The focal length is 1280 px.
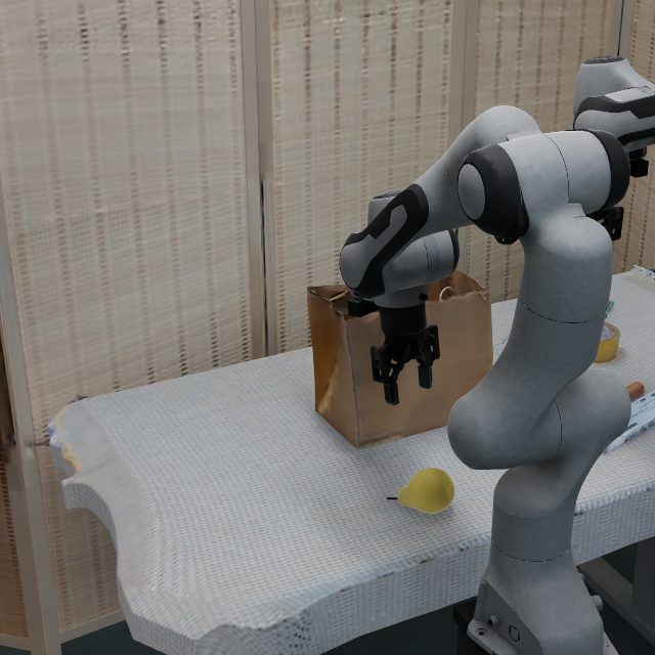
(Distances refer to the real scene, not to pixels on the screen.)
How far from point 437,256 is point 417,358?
0.875 ft

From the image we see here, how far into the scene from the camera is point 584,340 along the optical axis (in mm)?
1560

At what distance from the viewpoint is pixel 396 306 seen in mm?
2008

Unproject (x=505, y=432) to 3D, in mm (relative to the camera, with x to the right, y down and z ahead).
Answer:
(224, 132, 1618)

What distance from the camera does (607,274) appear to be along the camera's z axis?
1.53m

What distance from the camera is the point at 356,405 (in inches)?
88.25

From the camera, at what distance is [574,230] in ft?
4.94

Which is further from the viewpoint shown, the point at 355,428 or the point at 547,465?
the point at 355,428

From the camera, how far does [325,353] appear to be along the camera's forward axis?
2310 mm

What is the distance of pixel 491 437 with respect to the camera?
5.309 feet

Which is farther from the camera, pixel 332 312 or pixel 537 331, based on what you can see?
pixel 332 312

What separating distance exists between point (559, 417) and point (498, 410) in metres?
0.09

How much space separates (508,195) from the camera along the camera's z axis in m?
1.50

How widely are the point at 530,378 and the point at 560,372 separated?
1.48 inches

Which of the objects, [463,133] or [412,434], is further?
[412,434]

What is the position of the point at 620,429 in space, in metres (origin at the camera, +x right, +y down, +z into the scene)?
(0.388, 0.135, 1.693)

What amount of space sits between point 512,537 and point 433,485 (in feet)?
1.14

